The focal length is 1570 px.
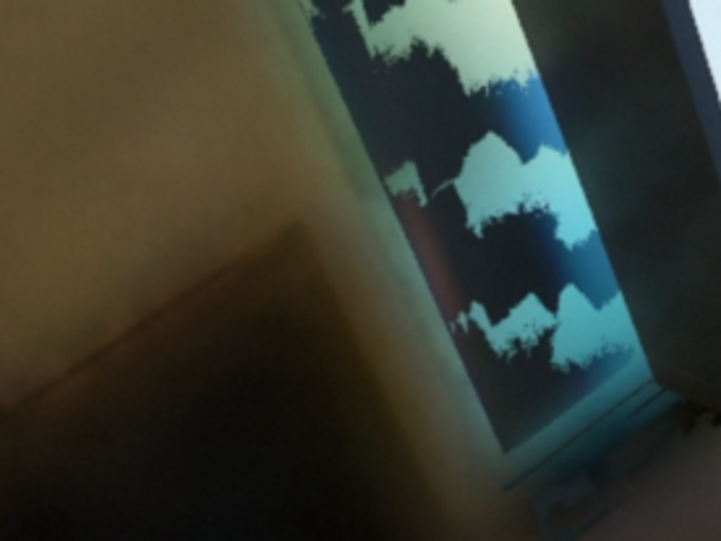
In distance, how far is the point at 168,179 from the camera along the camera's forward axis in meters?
0.982

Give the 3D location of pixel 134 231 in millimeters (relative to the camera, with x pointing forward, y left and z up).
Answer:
(979, 137, 23)

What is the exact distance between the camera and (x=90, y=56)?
94.2cm

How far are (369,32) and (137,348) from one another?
25.0 centimetres

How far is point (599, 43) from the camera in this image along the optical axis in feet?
3.283

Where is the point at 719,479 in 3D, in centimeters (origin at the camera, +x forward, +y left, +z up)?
(126.7, -29.6, -17.2)

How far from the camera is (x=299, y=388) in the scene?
41.64 inches

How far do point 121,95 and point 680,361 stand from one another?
0.458m

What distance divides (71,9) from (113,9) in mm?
25

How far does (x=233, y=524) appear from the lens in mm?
1057

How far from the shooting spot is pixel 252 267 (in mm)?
1022

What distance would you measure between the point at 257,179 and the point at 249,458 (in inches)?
7.39

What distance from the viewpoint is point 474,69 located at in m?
1.067

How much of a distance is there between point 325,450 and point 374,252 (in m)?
0.141

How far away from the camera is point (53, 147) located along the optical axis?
3.097 feet

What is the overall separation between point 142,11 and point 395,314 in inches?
10.62

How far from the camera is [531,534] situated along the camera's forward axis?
1.183 m

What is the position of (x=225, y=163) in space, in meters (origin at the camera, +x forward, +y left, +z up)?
(0.997, 0.083, 0.066)
